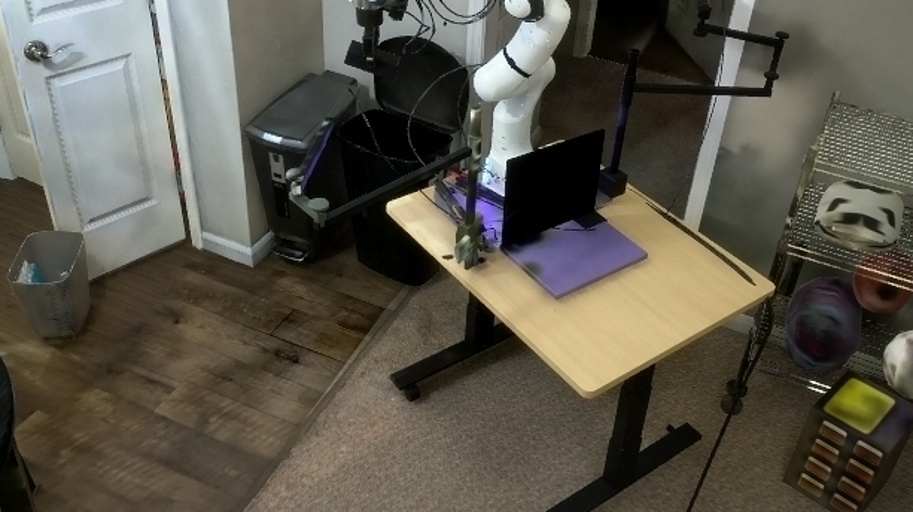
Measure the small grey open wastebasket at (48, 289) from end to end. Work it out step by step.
Real size ≈ 38.5 cm
Edges: (44, 231), (53, 343)
Apparent size = √((53 - 44)² + (343 - 231)²) = 112 px
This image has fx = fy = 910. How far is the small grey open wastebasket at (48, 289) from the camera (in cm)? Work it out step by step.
Depth = focal length · real size / apparent size = 910 · 38.5 / 112 = 312.8 cm
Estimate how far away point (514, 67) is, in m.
2.42
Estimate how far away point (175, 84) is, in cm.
315.8
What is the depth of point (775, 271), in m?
2.73
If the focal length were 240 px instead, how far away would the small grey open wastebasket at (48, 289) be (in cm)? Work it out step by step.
Depth = focal length · real size / apparent size = 240 · 38.5 / 112 = 82.5 cm
